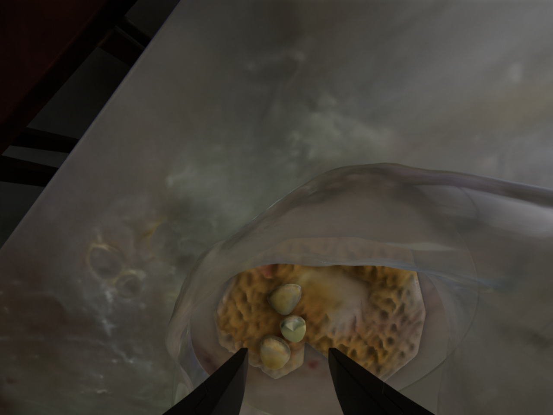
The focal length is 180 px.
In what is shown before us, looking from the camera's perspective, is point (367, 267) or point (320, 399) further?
point (320, 399)

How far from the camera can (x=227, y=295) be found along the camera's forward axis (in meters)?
0.16

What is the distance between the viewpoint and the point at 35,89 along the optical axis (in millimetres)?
308

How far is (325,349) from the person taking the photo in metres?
0.17

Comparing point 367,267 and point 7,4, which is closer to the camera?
point 367,267

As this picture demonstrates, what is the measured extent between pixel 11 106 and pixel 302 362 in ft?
1.90

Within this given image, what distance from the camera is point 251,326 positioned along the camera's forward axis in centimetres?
16.0

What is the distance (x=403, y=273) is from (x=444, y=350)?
98mm

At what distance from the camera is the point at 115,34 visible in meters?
0.33

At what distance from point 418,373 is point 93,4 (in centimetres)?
64.0

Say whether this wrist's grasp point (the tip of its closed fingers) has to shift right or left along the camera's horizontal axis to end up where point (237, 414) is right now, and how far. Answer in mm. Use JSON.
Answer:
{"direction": "left", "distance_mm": 24}

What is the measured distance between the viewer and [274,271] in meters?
0.15

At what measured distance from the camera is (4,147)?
34.5 centimetres

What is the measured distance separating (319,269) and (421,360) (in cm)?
13.8

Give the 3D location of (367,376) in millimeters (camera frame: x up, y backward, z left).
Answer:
(-71, -77, -38)

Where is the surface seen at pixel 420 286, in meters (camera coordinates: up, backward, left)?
(-0.070, -0.163, -0.127)

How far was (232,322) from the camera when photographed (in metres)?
0.16

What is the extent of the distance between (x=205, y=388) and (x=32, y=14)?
0.55 metres

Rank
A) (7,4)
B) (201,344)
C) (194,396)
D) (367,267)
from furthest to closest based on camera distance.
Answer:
(7,4)
(201,344)
(367,267)
(194,396)

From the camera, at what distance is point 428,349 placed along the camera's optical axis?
0.572 ft

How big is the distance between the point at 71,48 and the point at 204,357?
49.6 centimetres

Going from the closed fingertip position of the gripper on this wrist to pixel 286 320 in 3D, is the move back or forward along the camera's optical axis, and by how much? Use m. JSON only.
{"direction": "forward", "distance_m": 0.043}

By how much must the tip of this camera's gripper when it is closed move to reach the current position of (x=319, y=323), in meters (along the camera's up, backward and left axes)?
(-0.018, -0.056, -0.031)

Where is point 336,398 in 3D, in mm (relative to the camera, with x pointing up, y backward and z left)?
(-191, -184, -60)

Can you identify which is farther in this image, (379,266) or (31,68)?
(31,68)

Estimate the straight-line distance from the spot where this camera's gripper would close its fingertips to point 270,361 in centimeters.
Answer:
6.2

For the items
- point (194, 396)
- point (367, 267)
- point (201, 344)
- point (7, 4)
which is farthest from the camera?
point (7, 4)
